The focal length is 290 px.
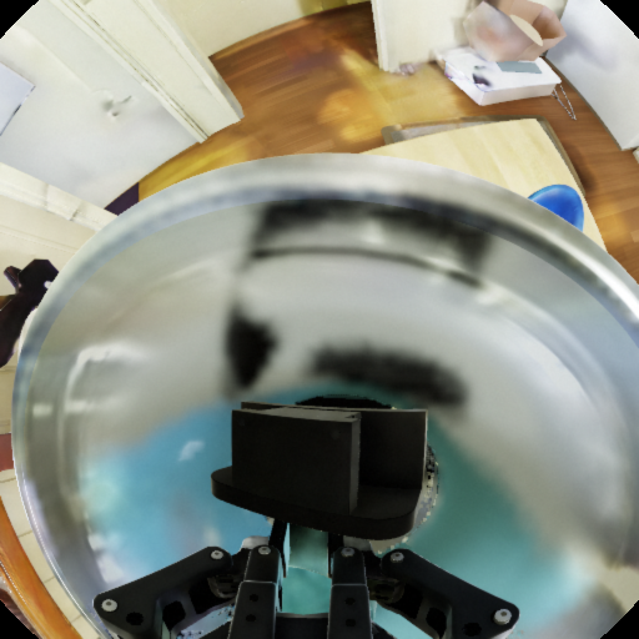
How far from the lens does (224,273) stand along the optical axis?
8.3cm

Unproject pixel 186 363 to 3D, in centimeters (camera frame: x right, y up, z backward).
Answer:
(-6.6, -2.2, -13.4)

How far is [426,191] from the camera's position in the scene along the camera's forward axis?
1.57 inches

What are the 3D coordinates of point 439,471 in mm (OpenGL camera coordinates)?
(75, -95, -156)

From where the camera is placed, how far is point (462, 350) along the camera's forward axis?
0.109m

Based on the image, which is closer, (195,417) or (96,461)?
(96,461)

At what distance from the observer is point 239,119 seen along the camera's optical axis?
1.284m

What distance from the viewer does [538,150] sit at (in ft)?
0.509

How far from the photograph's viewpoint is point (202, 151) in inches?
52.69

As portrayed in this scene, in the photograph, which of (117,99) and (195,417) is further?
(117,99)

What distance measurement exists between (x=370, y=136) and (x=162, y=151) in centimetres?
113.8

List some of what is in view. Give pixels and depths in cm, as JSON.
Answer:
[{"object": "paper bag", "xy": [483, 35], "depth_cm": 75.0}, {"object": "white flat box", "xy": [482, 74], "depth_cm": 91.1}, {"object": "storage box", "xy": [482, 95], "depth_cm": 96.0}]

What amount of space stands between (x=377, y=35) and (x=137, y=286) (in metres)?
1.619

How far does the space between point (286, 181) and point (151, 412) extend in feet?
0.475

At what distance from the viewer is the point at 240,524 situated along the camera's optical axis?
0.170 m

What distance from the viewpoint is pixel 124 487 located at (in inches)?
4.84

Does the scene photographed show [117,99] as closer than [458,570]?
No

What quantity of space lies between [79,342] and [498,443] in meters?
0.190
